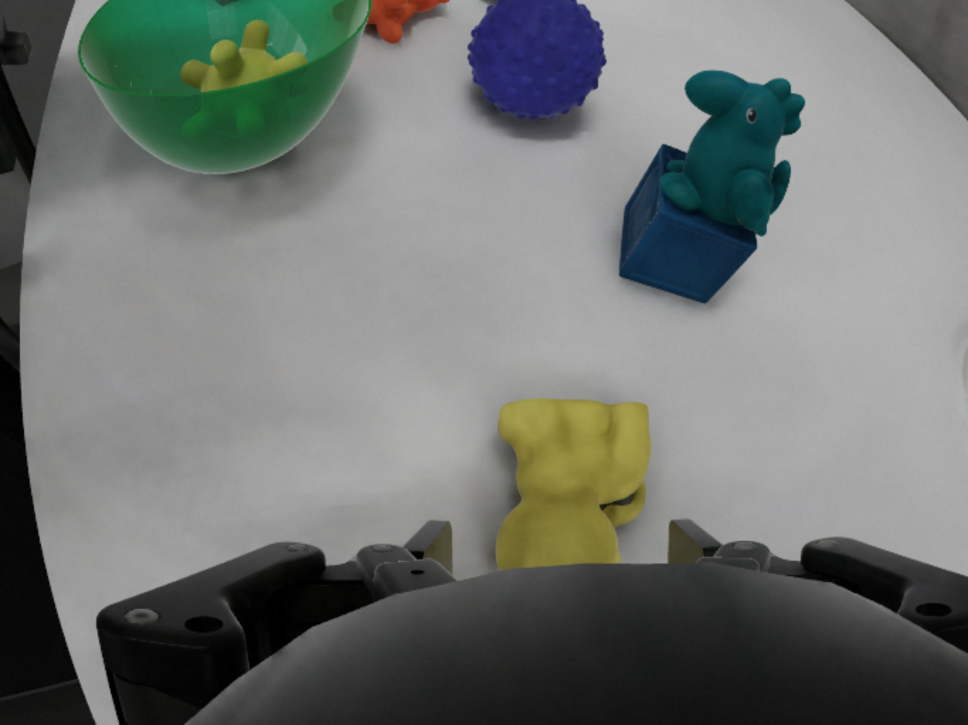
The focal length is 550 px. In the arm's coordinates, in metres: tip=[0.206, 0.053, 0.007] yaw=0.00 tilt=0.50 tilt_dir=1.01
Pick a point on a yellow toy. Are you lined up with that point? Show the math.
Yellow toy: at (566, 524)
Going straight down, the gripper lands at: (545, 554)
Error right in the picture ≈ 0.007 m
Error up in the picture ≈ 0.011 m
Picture right, in the arm's axes = (cos(yaw), sin(yaw)) = (cos(0.00), sin(0.00)) = (1.000, 0.000)
Picture up, in the arm's axes = (-sin(yaw), cos(yaw)) = (0.000, 1.000)
Move = error right × picture right + error up × picture up = 0.007 × (1.000, 0.000) + 0.011 × (0.000, 1.000) = (0.007, 0.011) m
Goal = tip + move = (0.206, 0.053) + (0.007, 0.011) = (0.213, 0.064) m
Distance to move = √(0.007² + 0.011²) = 0.013 m
Lined up (within 0.02 m)? 0.013 < 0.02, so yes
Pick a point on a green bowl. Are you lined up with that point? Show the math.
Green bowl: at (302, 17)
Going straight down, the gripper lands at: (545, 554)
Error right in the picture ≈ -0.150 m
Error up in the picture ≈ 0.274 m
Picture right, in the arm's axes = (cos(yaw), sin(yaw)) = (cos(0.00), sin(0.00)) = (1.000, 0.000)
Picture up, in the arm's axes = (-sin(yaw), cos(yaw)) = (0.000, 1.000)
Move = error right × picture right + error up × picture up = -0.150 × (1.000, 0.000) + 0.274 × (0.000, 1.000) = (-0.150, 0.274) m
Goal = tip + move = (0.206, 0.053) + (-0.150, 0.274) = (0.056, 0.327) m
Distance to move = √((-0.150)² + 0.274²) = 0.312 m
Lined up (within 0.02 m)? 0.312 ≥ 0.02, so no
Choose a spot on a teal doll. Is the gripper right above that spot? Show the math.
Teal doll: at (729, 173)
Going straight down, the gripper lands at: (545, 554)
Error right in the picture ≈ 0.075 m
Error up in the picture ≈ 0.155 m
Picture right, in the arm's axes = (cos(yaw), sin(yaw)) = (cos(0.00), sin(0.00)) = (1.000, 0.000)
Picture up, in the arm's axes = (-sin(yaw), cos(yaw)) = (0.000, 1.000)
Move = error right × picture right + error up × picture up = 0.075 × (1.000, 0.000) + 0.155 × (0.000, 1.000) = (0.075, 0.155) m
Goal = tip + move = (0.206, 0.053) + (0.075, 0.155) = (0.281, 0.208) m
Distance to move = √(0.075² + 0.155²) = 0.172 m
Lined up (within 0.02 m)? 0.172 ≥ 0.02, so no
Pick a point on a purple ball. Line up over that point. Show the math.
Purple ball: at (535, 68)
Going straight down, the gripper lands at: (545, 554)
Error right in the picture ≈ -0.008 m
Error up in the picture ≈ 0.246 m
Picture right, in the arm's axes = (cos(yaw), sin(yaw)) = (cos(0.00), sin(0.00)) = (1.000, 0.000)
Picture up, in the arm's axes = (-sin(yaw), cos(yaw)) = (0.000, 1.000)
Move = error right × picture right + error up × picture up = -0.008 × (1.000, 0.000) + 0.246 × (0.000, 1.000) = (-0.008, 0.246) m
Goal = tip + move = (0.206, 0.053) + (-0.008, 0.246) = (0.198, 0.299) m
Distance to move = √((-0.008)² + 0.246²) = 0.246 m
Lined up before the move (within 0.02 m)? 0.246 ≥ 0.02, so no
